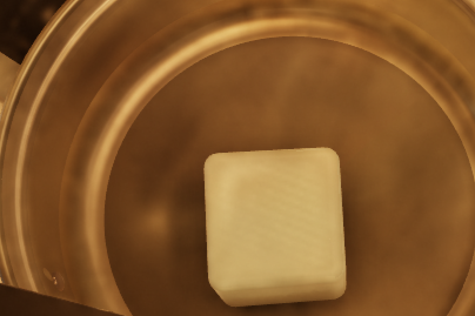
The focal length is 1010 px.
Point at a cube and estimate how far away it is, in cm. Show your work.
Position in the image: (288, 216)
Edge pixels: (270, 150), (278, 302)
Span in pixels = √((278 − 270)² + (302 − 150)²) = 152 px
Actual span ≈ 2.9 cm
Depth = focal length × actual span ÷ span in pixels = 1010 × 2.9 ÷ 152 = 19.3 cm
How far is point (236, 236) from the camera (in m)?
0.175
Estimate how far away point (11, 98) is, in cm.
17.4
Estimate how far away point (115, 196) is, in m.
0.202
